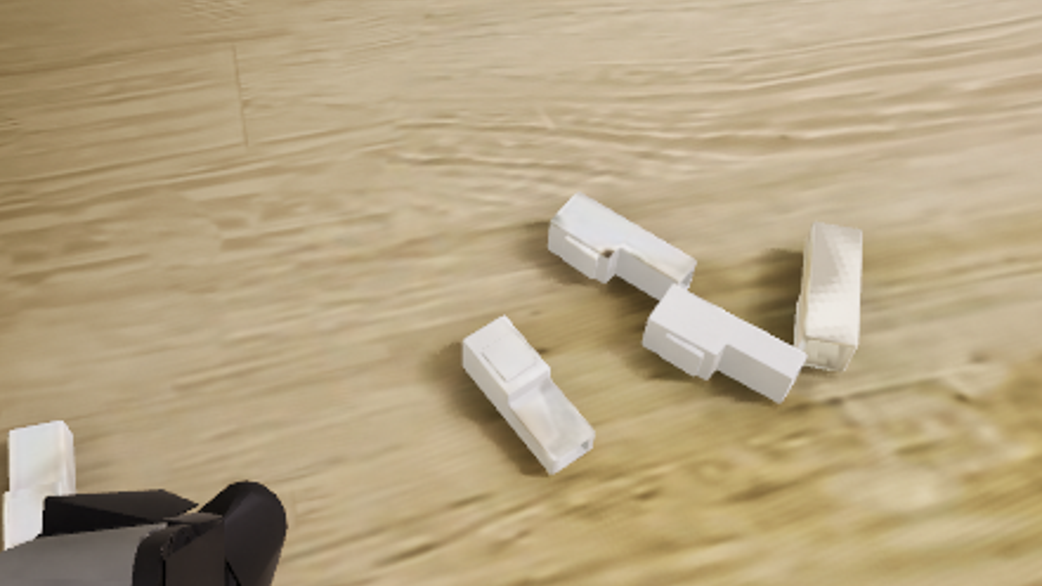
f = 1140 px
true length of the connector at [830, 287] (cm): 2.7
